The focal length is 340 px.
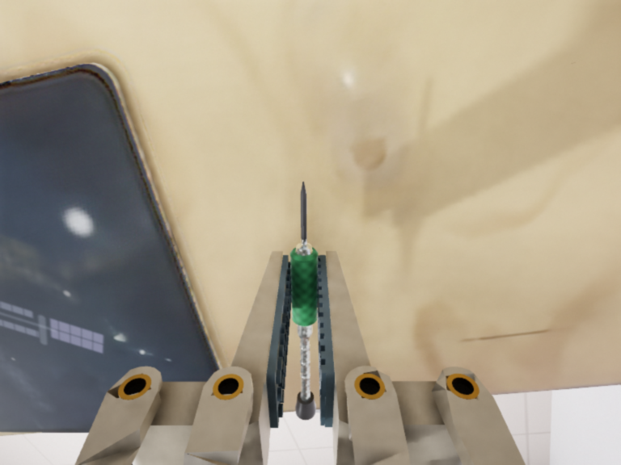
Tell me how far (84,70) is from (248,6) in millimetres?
65

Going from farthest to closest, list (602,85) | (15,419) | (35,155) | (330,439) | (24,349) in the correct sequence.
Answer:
(330,439) > (15,419) > (24,349) > (35,155) > (602,85)

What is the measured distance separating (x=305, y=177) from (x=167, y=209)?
0.065m

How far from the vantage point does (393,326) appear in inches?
6.70

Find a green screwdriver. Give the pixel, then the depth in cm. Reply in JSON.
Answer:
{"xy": [308, 305], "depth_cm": 12.3}

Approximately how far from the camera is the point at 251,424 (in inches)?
2.59

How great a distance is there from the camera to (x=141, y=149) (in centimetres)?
14.0

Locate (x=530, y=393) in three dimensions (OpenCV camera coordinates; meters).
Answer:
(0.761, 0.557, 1.189)

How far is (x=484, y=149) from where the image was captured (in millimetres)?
128

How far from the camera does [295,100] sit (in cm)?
12.7

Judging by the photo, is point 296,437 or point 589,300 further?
point 296,437

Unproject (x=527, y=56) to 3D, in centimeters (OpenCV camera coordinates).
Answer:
(7.1, -5.8, 11.3)

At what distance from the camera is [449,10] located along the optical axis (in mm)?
110

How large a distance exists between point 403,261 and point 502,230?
4.1cm

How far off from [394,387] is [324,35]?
110 millimetres

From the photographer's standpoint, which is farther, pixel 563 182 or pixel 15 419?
pixel 15 419

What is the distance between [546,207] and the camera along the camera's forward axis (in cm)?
13.5

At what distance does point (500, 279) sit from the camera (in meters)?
0.152
